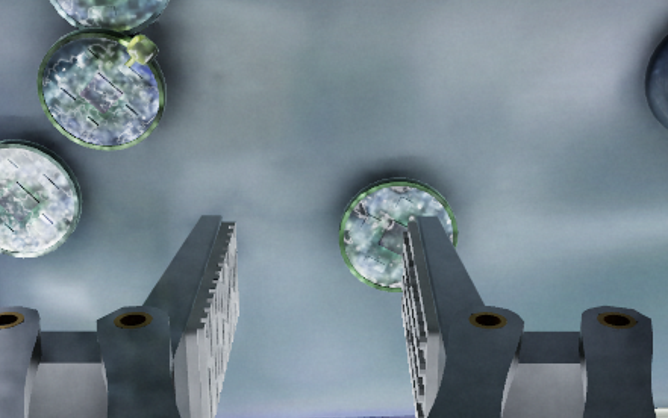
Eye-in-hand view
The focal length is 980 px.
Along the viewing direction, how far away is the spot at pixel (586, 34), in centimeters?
approximately 22.4 cm
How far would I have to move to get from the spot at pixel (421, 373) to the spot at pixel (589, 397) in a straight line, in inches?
approximately 1.6 in
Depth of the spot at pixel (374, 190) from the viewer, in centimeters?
approximately 23.1 cm
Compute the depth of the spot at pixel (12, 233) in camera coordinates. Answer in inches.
approximately 9.2 in
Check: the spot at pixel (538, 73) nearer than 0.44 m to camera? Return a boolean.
true
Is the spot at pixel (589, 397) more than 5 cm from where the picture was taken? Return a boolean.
true
